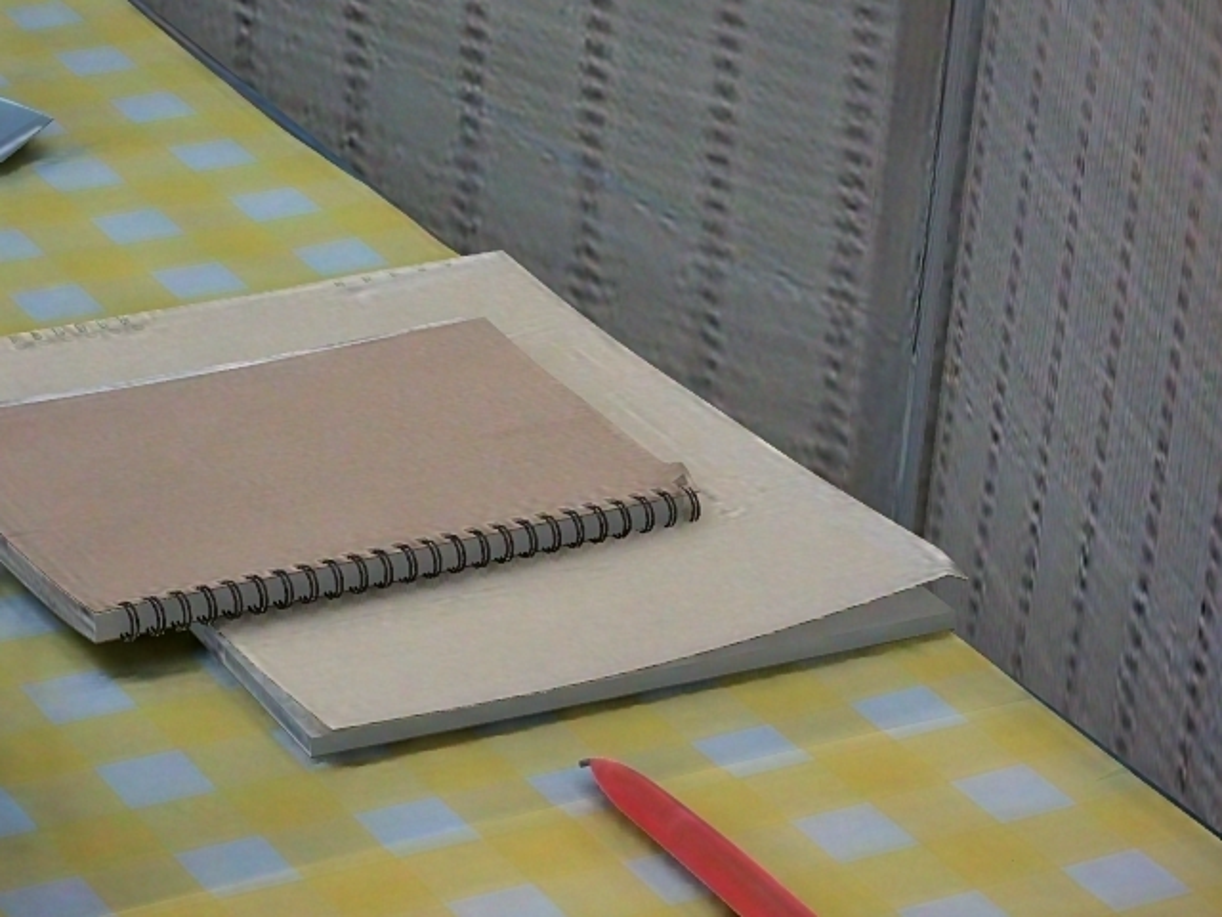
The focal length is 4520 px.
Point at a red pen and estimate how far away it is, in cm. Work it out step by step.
Position in the image: (701, 860)
Edge pixels: (679, 861), (710, 825)
Size in pixels = √((710 - 679)² + (861 - 825)²) = 48 px
Actual size ≈ 1.3 cm
Distance from the camera = focal length · actual size / size in pixels = 4520 · 1.3 / 48 = 122.4 cm
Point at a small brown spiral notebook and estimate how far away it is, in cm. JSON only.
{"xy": [262, 453], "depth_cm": 145.0}
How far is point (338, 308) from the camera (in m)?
1.58
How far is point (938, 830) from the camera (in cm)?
129.1
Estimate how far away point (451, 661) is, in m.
1.35
